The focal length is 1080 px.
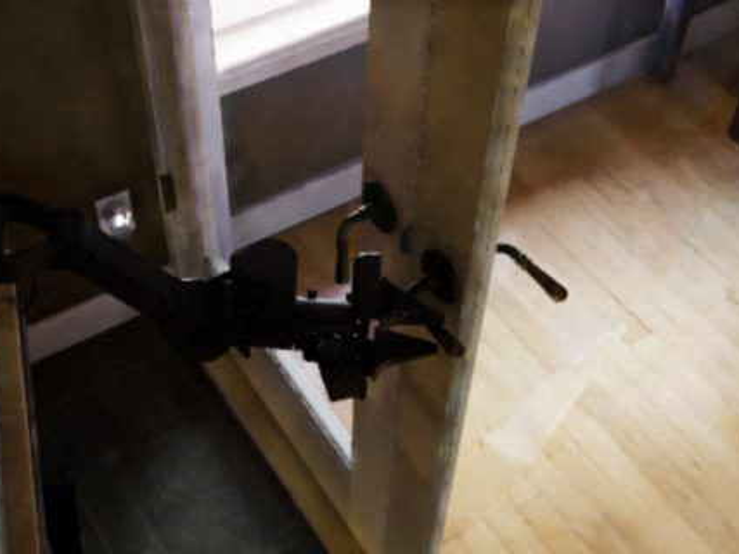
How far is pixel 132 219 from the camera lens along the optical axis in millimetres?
2156

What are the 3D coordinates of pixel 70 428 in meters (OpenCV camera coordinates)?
(-0.597, 0.302, 2.158)

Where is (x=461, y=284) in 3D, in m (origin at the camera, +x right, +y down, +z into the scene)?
(0.100, 0.009, 1.188)

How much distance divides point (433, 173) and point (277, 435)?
1.106m

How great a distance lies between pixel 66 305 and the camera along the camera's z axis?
7.288 feet

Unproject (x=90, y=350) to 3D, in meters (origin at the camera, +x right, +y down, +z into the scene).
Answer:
(-0.587, 0.155, 2.282)

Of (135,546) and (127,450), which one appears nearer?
(135,546)

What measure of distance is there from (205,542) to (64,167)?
2.420 ft

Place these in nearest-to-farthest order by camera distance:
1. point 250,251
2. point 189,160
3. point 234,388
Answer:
point 250,251
point 189,160
point 234,388

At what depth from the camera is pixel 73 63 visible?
1.825 meters

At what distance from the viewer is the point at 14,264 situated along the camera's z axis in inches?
38.75

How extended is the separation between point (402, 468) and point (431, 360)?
31.1cm

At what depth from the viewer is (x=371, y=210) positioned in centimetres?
127.1

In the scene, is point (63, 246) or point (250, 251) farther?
point (250, 251)

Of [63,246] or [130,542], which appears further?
[130,542]

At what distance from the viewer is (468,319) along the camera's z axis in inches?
48.07

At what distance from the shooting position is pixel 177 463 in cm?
211.7

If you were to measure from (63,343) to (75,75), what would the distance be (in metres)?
0.659

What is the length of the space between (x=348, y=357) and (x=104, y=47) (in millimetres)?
991

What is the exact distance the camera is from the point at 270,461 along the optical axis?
209.7 cm

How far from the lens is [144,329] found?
2.322 m

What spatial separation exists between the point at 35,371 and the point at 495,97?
154.3 centimetres

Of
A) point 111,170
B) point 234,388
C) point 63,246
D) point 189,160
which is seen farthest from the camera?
point 234,388
